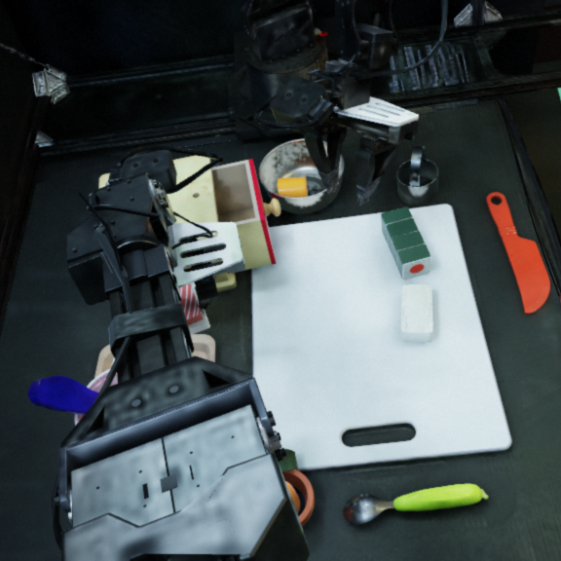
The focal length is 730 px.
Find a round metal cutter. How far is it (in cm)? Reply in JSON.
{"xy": [407, 195], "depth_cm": 100.2}
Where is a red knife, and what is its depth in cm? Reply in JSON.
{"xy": [540, 288], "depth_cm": 89.3}
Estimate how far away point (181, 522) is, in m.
0.296
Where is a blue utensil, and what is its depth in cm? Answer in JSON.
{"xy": [71, 392], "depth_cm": 72.1}
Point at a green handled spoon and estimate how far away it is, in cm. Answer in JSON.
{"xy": [354, 511], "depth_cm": 74.5}
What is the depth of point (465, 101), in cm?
113.2
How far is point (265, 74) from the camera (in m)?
1.068
